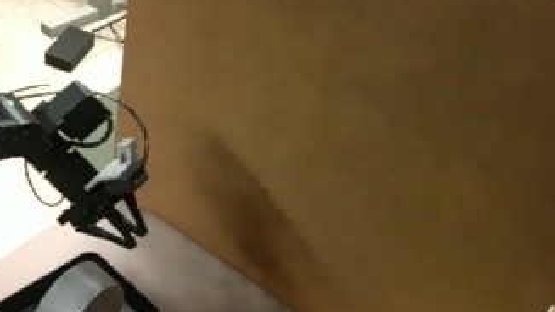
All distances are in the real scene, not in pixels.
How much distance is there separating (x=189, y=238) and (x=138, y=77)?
33.1 cm

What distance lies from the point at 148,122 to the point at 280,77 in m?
0.33

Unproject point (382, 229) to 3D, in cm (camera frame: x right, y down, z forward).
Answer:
(16.3, 11.4, 119.4)

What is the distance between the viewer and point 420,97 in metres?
1.03

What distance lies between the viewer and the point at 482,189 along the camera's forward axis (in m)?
1.04

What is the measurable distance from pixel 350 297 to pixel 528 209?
1.336 ft

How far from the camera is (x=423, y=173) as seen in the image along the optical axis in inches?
43.00

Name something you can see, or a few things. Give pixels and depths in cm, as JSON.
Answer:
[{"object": "brown board", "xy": [328, 60], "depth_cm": 109.5}]

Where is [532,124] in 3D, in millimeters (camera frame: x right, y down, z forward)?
(320, -40, 949)

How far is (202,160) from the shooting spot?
1.36 metres

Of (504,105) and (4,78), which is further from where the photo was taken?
(4,78)

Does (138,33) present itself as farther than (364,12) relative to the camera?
Yes

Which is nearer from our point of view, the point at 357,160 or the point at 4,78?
the point at 357,160

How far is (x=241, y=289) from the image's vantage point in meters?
1.44

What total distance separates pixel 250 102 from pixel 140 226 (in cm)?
25.2

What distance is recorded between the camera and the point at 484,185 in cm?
103.9

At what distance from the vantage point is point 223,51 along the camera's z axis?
1.21 metres

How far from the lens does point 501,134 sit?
983mm
